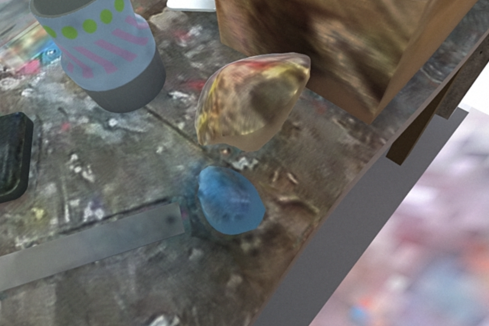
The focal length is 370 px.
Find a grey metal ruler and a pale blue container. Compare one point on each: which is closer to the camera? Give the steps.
Grey metal ruler: pixel (112, 235), depth ≈ 26.3 cm
Pale blue container: pixel (126, 78), depth ≈ 29.5 cm
Comparison: 26.3 < 29.5
Closer: grey metal ruler
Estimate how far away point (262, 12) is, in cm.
27.3
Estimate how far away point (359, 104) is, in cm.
27.3
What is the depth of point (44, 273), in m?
0.26
